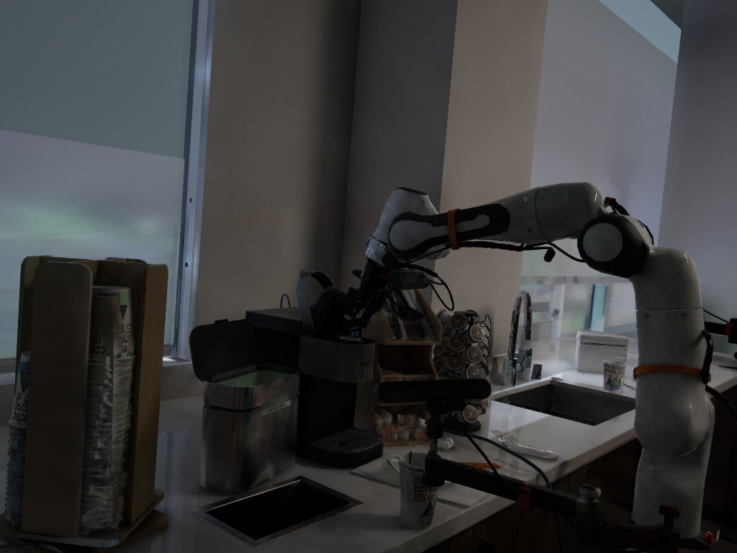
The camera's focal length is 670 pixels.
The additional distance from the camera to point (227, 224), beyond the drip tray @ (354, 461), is 0.6 metres.
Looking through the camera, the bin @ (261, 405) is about 1.4 metres away.
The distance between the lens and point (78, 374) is 1.0 metres.
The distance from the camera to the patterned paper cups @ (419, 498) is 1.3 metres.
